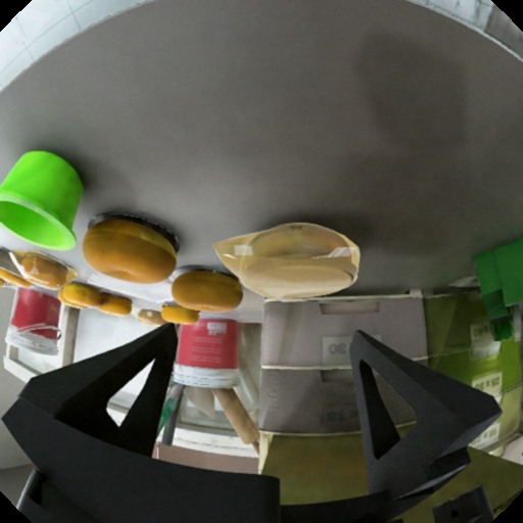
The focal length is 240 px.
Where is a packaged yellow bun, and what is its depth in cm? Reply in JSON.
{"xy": [329, 265], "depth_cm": 14.2}
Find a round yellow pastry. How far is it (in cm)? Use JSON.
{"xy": [194, 280], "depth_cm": 24.6}
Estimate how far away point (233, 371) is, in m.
0.56
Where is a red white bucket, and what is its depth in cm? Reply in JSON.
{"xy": [204, 365], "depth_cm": 52.3}
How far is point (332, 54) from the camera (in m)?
0.06
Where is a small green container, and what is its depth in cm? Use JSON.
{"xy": [40, 189], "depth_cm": 8.2}
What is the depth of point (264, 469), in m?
0.16
